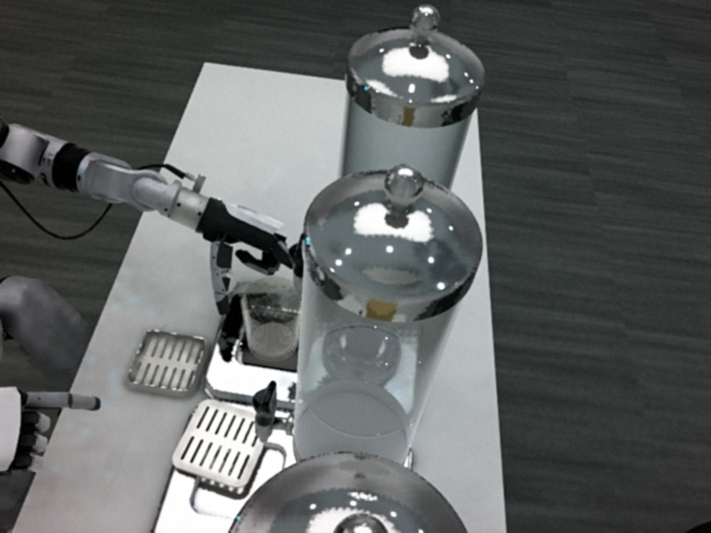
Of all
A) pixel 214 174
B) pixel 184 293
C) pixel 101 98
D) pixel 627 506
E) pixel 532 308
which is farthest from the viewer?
pixel 101 98

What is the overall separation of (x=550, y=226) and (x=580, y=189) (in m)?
0.251

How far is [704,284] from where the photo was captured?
2.152 m

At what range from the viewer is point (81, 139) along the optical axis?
2308mm

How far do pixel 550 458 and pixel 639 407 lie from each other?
323mm

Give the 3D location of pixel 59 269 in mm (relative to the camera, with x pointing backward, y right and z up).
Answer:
(-1934, -856, -9)

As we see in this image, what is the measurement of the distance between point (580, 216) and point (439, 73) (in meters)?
1.858

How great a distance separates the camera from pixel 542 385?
72.45 inches

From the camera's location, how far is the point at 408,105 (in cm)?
57.6

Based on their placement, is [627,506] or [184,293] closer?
[184,293]

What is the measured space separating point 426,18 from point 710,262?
2.005 metres

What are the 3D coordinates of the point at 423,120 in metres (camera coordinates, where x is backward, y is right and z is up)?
(-0.586, 0.060, 0.128)

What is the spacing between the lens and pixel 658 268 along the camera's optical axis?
2178 millimetres

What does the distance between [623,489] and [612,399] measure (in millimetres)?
259

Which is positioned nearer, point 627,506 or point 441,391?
point 441,391

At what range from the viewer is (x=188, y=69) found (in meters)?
2.636

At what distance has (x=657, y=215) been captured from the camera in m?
2.350

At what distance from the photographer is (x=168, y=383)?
0.941 m

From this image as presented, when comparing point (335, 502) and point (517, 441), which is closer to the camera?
point (335, 502)

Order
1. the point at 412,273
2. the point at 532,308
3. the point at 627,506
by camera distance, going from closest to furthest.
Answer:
the point at 412,273, the point at 627,506, the point at 532,308

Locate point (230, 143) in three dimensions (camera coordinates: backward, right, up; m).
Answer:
(-1.289, -0.242, 0.237)

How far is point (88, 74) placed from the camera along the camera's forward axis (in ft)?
8.373

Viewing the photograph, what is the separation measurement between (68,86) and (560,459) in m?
2.126
